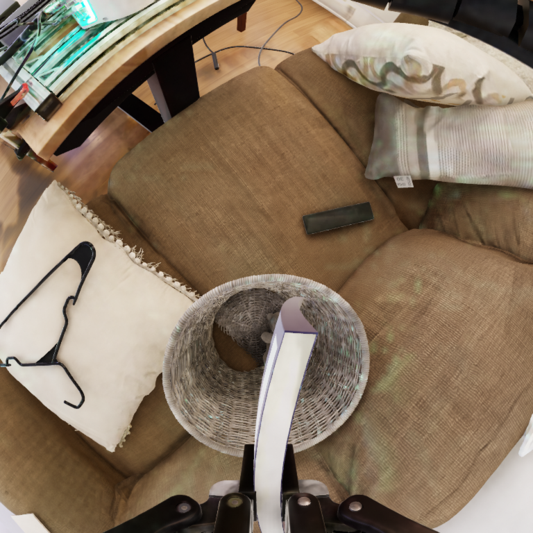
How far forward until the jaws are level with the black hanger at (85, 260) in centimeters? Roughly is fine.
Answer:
27cm
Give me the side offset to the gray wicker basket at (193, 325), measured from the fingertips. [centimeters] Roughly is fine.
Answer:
11cm left
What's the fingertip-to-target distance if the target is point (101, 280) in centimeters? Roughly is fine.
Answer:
45cm
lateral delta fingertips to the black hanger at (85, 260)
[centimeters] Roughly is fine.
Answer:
31cm left
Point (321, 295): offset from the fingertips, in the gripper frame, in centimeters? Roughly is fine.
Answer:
8cm right, then 6cm up, then 25cm forward
